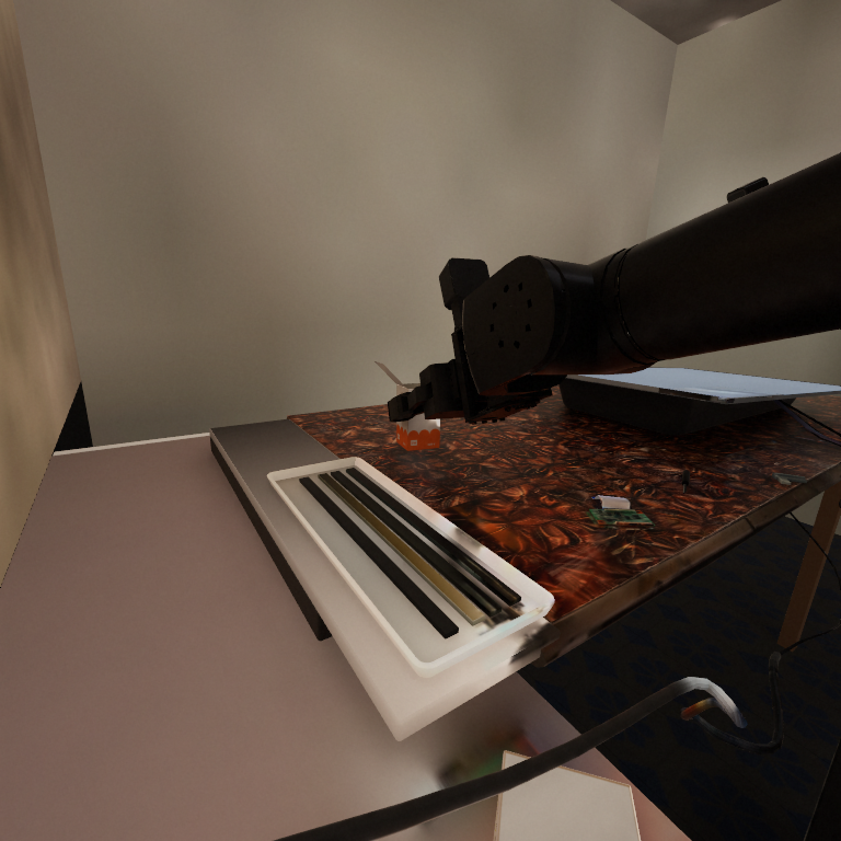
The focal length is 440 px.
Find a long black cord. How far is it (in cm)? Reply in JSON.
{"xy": [465, 794], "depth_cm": 10.3}
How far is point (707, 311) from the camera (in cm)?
21.9
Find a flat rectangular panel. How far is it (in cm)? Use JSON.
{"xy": [587, 395], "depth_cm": 89.4}
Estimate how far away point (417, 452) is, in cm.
65.3
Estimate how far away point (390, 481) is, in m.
0.52
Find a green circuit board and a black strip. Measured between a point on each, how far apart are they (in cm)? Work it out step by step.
Green circuit board: pixel (622, 519), depth ≈ 46.6 cm
Black strip: pixel (406, 536), depth ≈ 41.2 cm
Difference across the image ≈ 22.9 cm
Depth difference = 46.6 - 41.2 = 5.4 cm
Total distance = sqrt(difference across the image^2 + depth difference^2) = sqrt(22.9^2 + 5.4^2) = 23.5 cm
